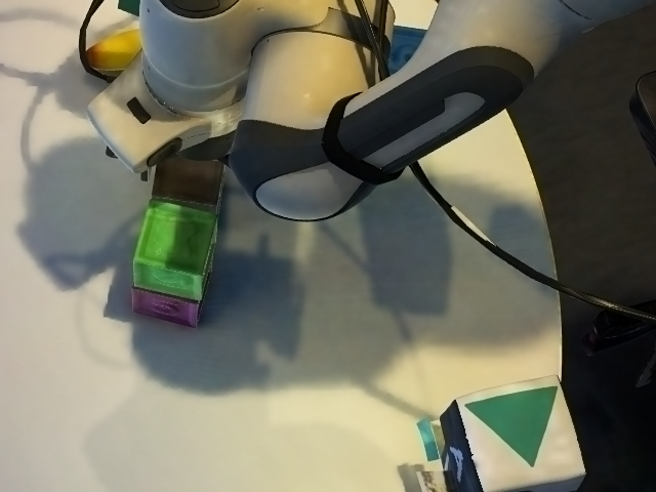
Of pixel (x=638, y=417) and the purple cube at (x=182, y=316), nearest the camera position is the purple cube at (x=182, y=316).
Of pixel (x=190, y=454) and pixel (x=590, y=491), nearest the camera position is pixel (x=190, y=454).
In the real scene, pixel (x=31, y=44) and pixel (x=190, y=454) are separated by 0.38 m, point to point.
